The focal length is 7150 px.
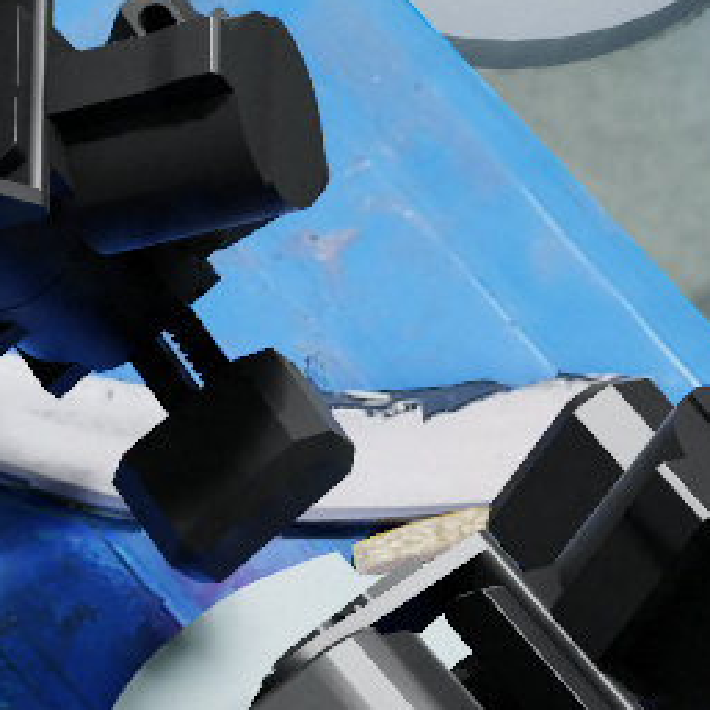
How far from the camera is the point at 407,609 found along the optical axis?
177.0 centimetres

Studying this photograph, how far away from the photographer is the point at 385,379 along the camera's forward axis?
2.326 meters

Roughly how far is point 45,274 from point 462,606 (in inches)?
11.39

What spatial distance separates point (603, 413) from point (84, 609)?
41.0 cm

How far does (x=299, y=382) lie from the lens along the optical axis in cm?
206.6

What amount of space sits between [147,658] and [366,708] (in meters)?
0.537

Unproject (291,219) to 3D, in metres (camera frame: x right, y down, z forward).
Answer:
(-0.021, -0.045, 2.355)

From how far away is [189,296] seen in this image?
81.67 inches

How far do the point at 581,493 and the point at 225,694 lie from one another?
0.361 metres

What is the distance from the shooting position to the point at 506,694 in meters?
1.794

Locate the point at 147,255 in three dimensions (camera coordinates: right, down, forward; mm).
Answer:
(-59, -29, 2051)

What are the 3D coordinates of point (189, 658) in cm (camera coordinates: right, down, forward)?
(-5.2, 9.6, 225.0)

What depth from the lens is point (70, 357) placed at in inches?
81.66

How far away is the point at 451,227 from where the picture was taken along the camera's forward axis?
2.357 meters

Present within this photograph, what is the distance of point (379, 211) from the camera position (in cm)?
235.8

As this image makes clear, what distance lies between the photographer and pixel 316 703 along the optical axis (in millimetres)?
1740
